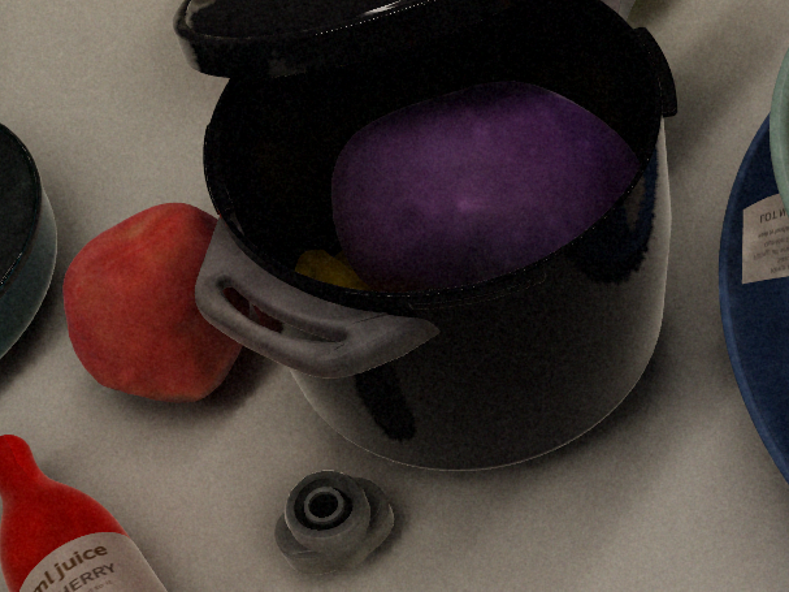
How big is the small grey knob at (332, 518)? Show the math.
True span ≈ 2.9 cm
Opposite edges: (288, 563), (370, 481)
Span in pixels = √((370 − 288)² + (563 − 481)²) = 116 px
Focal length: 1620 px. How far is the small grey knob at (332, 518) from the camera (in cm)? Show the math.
Distance from the camera = focal length × true span ÷ span in pixels = 1620 × 2.9 ÷ 116 = 40.5 cm
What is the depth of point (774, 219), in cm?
40.6
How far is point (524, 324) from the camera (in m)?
0.375
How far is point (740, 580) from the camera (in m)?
0.396
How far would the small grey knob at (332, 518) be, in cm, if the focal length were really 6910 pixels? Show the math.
Distance from the camera = focal length × true span ÷ span in pixels = 6910 × 2.9 ÷ 116 = 172.8 cm
